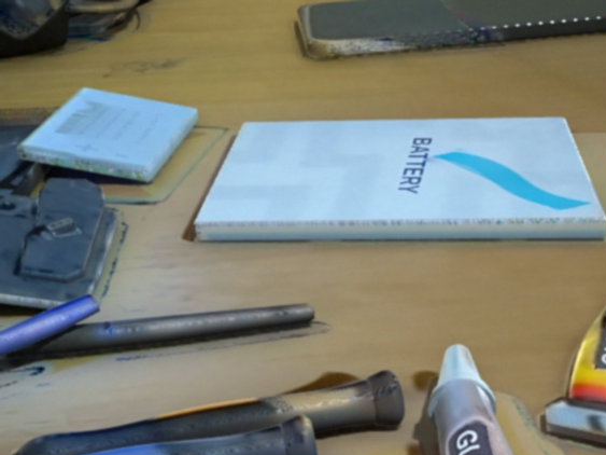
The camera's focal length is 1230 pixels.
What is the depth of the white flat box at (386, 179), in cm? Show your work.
Actual size ≈ 13.6 cm
Edge pixels: (215, 180), (589, 178)
Apparent size = √((589 − 215)² + (180 − 178)²) = 374 px
Depth = focal length × actual size ÷ apparent size = 1230 × 13.6 ÷ 374 = 44.7 cm
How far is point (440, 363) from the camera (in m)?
0.348
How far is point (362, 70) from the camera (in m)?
0.582
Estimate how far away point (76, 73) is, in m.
0.605
